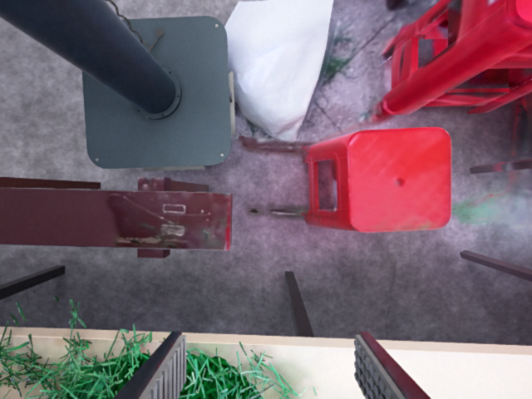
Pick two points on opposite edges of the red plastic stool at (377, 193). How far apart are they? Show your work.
Real size ≈ 28.1 cm
Edge pixels: (376, 129), (379, 231)
Apparent size = sqrt((379 - 376)^2 + (231 - 129)^2) = 102 px
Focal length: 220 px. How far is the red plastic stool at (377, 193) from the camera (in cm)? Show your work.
Distance from the camera = focal length * real size / apparent size = 220 * 28.1 / 102 = 60.6 cm
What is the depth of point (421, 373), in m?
0.289
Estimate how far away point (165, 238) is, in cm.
54.8
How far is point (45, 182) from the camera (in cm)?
80.8
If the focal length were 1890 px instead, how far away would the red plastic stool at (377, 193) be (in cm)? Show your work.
Distance from the camera = focal length * real size / apparent size = 1890 * 28.1 / 102 = 520.7 cm
